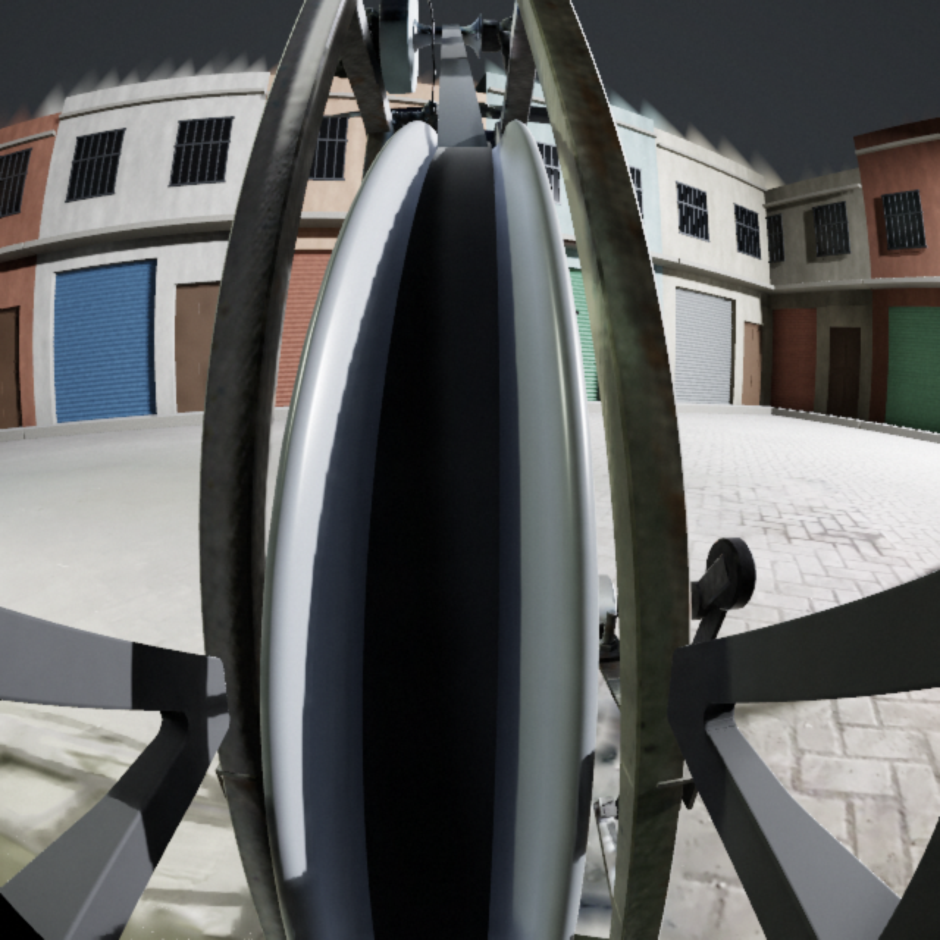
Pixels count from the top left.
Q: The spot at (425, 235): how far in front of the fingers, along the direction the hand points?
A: The spot at (425, 235): 7 millimeters.
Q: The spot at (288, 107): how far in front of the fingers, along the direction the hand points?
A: The spot at (288, 107): 98 millimeters.
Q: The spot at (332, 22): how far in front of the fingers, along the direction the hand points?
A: The spot at (332, 22): 93 millimeters.
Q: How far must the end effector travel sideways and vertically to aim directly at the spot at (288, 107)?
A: Translate 88 millimeters left and 231 millimeters up.
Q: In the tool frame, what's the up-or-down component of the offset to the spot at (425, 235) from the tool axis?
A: The spot at (425, 235) is 88 millimeters up.
